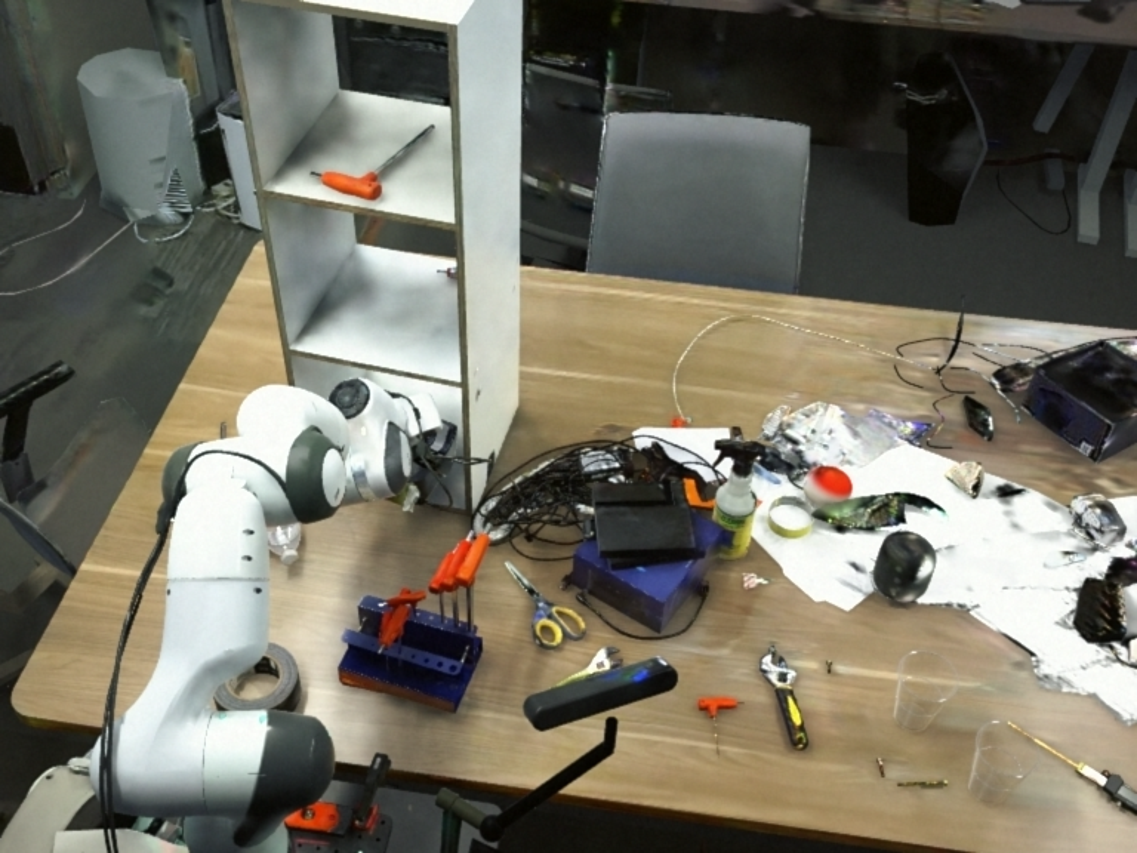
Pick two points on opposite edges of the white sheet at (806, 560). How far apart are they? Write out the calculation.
True size ~ 20.9 cm
Edges: (756, 540), (873, 587)
Size in pixels = sqrt((873 - 756)**2 + (587 - 540)**2) = 126 px
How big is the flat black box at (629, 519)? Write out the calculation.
True size ~ 15.4 cm
Edges: (595, 521), (689, 517)
Size in pixels = sqrt((689 - 595)**2 + (521 - 517)**2) = 94 px
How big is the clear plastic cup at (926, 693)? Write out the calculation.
True size ~ 11.7 cm
Edges: (924, 728), (930, 651)
Size in pixels = sqrt((930 - 924)**2 + (728 - 651)**2) = 77 px
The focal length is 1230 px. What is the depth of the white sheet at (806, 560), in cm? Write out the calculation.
Distance from the camera = focal length * true size / size in pixels = 1230 * 20.9 / 126 = 204.0 cm
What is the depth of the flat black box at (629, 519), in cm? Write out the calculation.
Distance from the camera = focal length * true size / size in pixels = 1230 * 15.4 / 94 = 201.5 cm
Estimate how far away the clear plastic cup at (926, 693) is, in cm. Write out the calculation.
Distance from the camera = focal length * true size / size in pixels = 1230 * 11.7 / 77 = 186.9 cm
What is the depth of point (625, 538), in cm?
195.4
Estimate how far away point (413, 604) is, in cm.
184.6
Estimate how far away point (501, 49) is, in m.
1.71
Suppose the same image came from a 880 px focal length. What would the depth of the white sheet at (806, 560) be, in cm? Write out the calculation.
Distance from the camera = focal length * true size / size in pixels = 880 * 20.9 / 126 = 146.0 cm
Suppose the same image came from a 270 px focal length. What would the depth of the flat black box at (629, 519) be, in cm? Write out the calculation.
Distance from the camera = focal length * true size / size in pixels = 270 * 15.4 / 94 = 44.2 cm
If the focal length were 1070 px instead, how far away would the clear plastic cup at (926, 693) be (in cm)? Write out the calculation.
Distance from the camera = focal length * true size / size in pixels = 1070 * 11.7 / 77 = 162.6 cm
